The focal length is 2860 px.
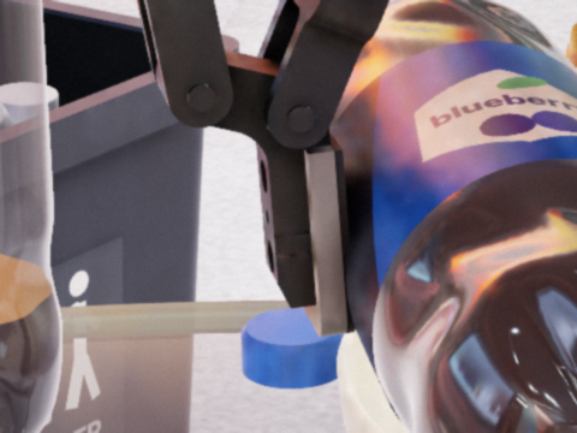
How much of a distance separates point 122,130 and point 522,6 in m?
1.235

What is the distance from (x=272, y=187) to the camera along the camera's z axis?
534mm

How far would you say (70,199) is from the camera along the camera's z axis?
1244 mm

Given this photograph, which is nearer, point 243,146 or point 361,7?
point 361,7

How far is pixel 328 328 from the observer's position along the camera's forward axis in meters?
0.540

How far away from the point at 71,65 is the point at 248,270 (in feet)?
1.848

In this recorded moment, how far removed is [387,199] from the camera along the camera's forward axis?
0.524 m

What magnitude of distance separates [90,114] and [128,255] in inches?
3.40

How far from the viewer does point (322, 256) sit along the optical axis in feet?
1.756

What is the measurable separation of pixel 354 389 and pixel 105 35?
0.591 m

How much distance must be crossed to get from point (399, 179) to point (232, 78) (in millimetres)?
36

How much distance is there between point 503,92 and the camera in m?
0.537

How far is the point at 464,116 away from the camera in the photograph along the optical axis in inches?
20.85

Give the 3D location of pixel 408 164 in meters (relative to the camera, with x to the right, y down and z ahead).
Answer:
(0.022, -0.010, 0.526)

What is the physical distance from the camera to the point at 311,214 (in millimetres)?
533

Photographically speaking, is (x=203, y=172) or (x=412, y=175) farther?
(x=203, y=172)

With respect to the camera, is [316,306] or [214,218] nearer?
[316,306]

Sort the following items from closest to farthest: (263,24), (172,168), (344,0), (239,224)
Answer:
1. (344,0)
2. (172,168)
3. (239,224)
4. (263,24)

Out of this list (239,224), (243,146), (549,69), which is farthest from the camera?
(243,146)

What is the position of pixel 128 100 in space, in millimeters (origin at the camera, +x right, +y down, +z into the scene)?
(-70, -50, 1242)

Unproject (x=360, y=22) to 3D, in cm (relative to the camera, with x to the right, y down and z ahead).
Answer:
(1.3, -3.5, 51.7)

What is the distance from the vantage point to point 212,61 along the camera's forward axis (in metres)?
0.520
